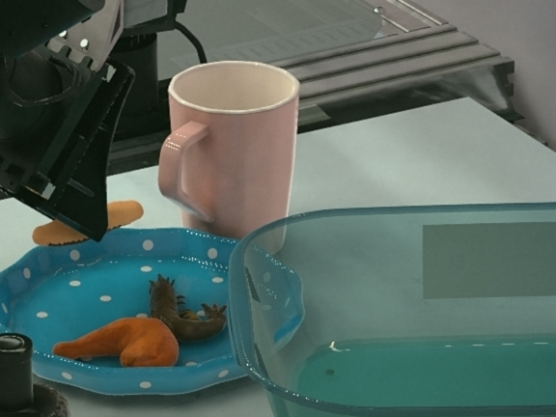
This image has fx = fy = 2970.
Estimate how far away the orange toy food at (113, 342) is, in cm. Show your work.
Actual size ≈ 6.8 cm
Endpoints: (65, 342), (177, 342)
Apparent size = 177 - 65 = 112 px
Distance from the camera = focal length * actual size / apparent size = 2970 * 6.8 / 112 = 180.3 cm
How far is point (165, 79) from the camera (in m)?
2.182
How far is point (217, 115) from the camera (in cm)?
187.0
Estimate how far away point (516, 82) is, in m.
2.229
